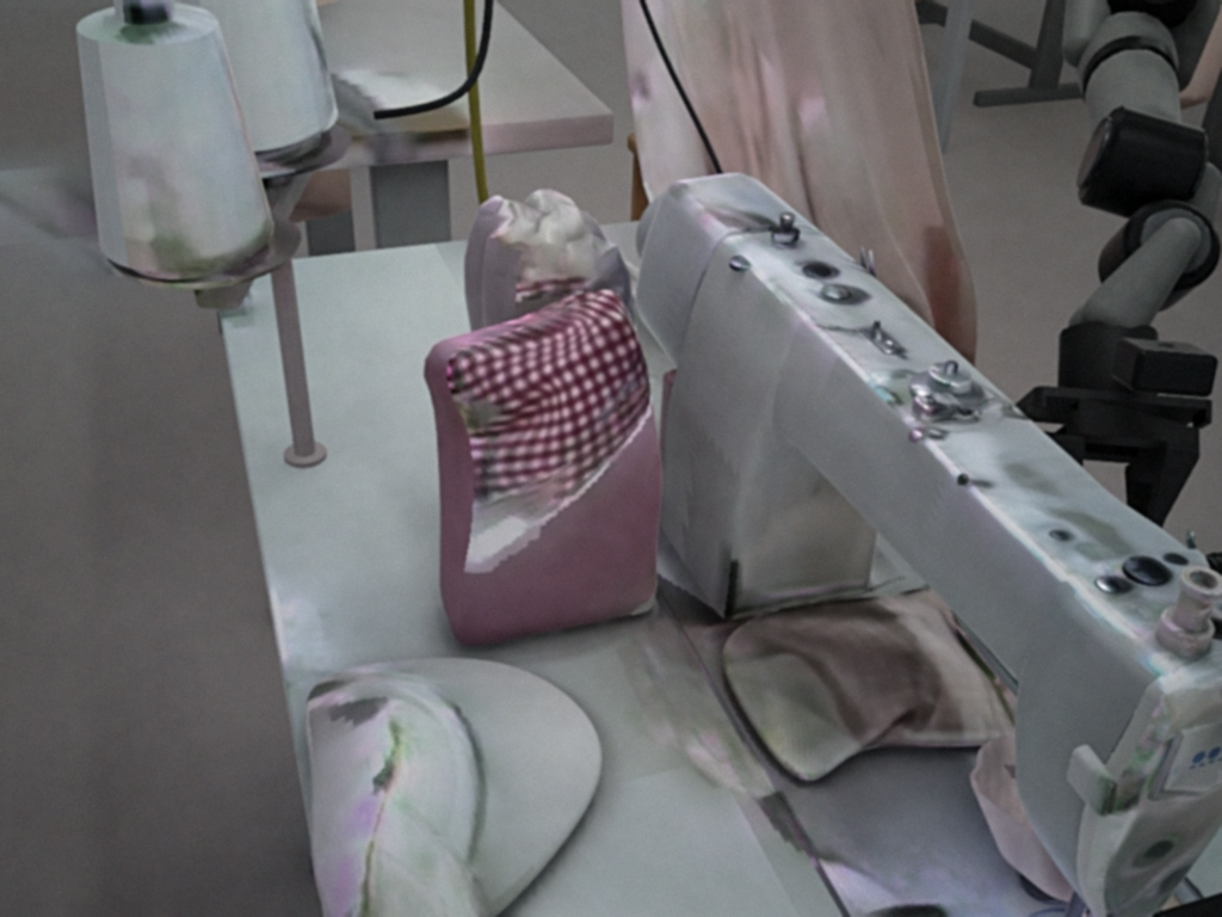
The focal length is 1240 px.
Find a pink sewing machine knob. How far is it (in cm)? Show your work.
Pixel: (1193, 635)
Endpoints: (1175, 653), (1209, 569)
Size in the image = √((1209 - 1175)² + (653 - 569)²) = 91 px
Physical size ≈ 3.3 cm
Depth = focal length · physical size / size in the image = 1240 · 3.3 / 91 = 45.0 cm
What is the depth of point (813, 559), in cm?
79.2
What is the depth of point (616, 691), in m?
0.740
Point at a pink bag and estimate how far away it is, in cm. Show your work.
Pixel: (582, 530)
Endpoints: (439, 483), (659, 450)
Size in the image = √((659 - 439)² + (483 - 450)²) = 222 px
Physical size ≈ 13.2 cm
Depth = focal length · physical size / size in the image = 1240 · 13.2 / 222 = 73.7 cm
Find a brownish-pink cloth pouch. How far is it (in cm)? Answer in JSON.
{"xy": [893, 647], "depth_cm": 73.7}
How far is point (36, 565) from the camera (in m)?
2.039
